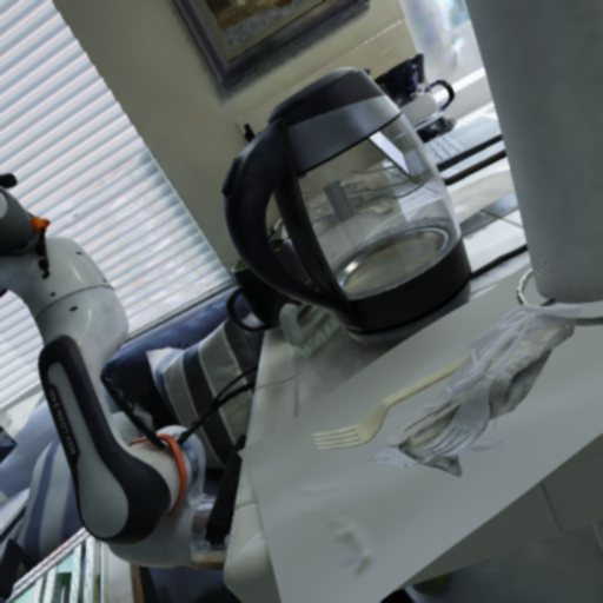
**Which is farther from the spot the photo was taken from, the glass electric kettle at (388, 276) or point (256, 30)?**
point (256, 30)

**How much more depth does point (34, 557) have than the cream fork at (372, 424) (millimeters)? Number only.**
808

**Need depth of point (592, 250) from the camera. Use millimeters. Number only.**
285

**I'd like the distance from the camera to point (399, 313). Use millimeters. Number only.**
372

